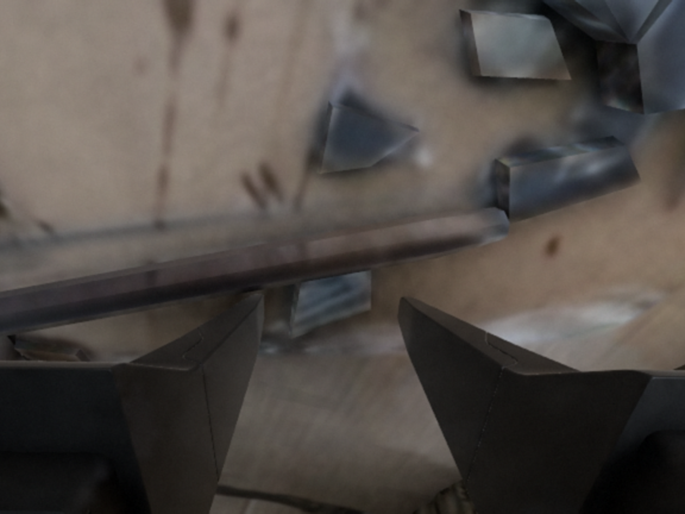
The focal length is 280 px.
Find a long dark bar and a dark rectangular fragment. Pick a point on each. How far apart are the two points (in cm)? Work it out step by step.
Long dark bar: at (460, 225), depth: about 9.1 cm
Dark rectangular fragment: at (520, 200), depth: about 9.4 cm
Difference across the image: about 2.3 cm
Depth difference = 9.4 - 9.1 = 0.3 cm
Total distance = sqrt(difference across the image^2 + depth difference^2) = sqrt(2.3^2 + 0.3^2) = 2.3 cm
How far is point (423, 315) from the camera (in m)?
0.09
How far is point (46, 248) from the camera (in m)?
0.11
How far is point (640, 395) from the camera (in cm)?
3.6
